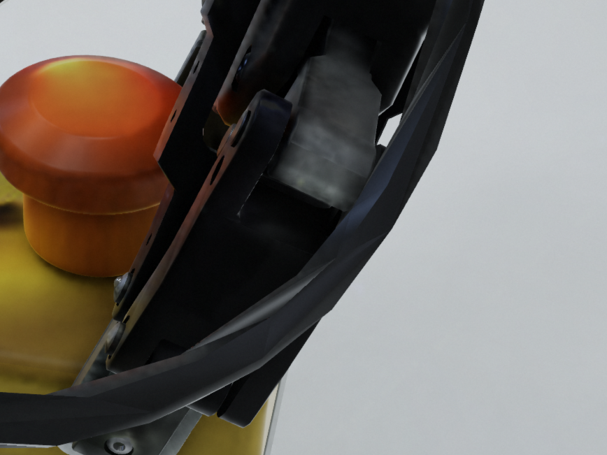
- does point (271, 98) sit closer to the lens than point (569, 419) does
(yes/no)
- Yes.
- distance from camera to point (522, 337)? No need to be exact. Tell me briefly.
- Approximately 62cm.
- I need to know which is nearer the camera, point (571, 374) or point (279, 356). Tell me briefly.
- Going with point (279, 356).
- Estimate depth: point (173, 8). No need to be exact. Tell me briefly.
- Approximately 76cm.
